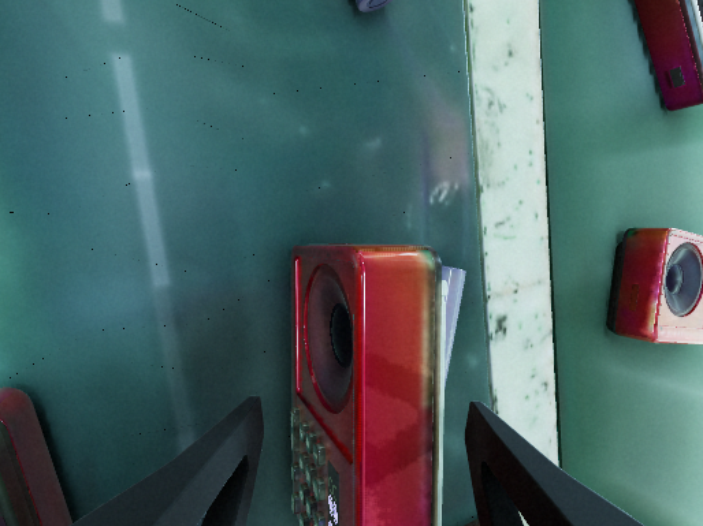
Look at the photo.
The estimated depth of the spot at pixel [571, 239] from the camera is 236 millimetres.
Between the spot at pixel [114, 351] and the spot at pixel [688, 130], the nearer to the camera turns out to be the spot at pixel [114, 351].
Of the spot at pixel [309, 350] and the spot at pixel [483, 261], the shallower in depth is the spot at pixel [309, 350].
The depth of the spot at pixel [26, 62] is 123 millimetres.
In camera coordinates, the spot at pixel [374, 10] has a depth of 169 millimetres.
